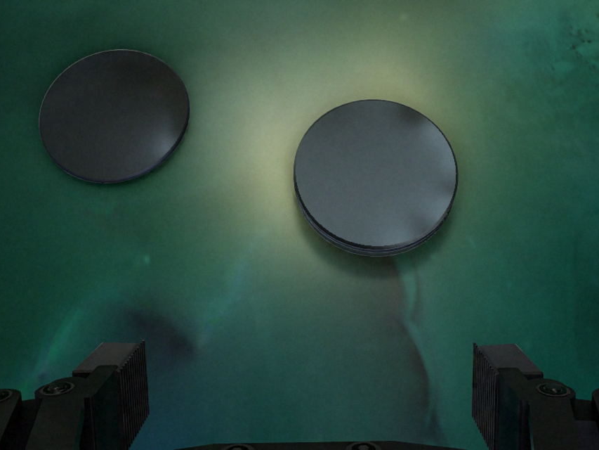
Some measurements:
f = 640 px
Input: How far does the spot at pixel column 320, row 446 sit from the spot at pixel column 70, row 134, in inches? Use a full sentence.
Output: From the spot at pixel column 70, row 134 to the spot at pixel column 320, row 446 it is 8.6 inches.
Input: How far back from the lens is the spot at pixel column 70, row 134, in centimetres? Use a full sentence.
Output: Looking through the camera, the spot at pixel column 70, row 134 is about 26.8 centimetres away.
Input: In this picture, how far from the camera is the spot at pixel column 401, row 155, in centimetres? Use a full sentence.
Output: The camera sees the spot at pixel column 401, row 155 at a depth of 24.6 centimetres.
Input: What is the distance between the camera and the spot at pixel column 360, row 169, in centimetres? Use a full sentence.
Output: Relative to the camera, the spot at pixel column 360, row 169 sits at a depth of 24.4 centimetres.
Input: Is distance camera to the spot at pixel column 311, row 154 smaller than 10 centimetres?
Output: nope
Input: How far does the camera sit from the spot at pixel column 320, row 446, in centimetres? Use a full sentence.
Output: Relative to the camera, the spot at pixel column 320, row 446 sits at a depth of 8.4 centimetres.
